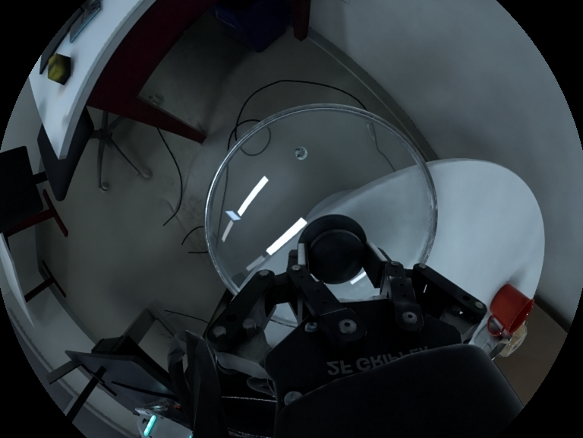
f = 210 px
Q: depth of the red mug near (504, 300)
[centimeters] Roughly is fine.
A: 23
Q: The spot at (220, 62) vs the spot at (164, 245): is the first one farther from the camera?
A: no
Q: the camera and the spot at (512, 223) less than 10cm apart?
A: no
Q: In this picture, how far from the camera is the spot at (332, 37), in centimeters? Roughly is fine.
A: 63
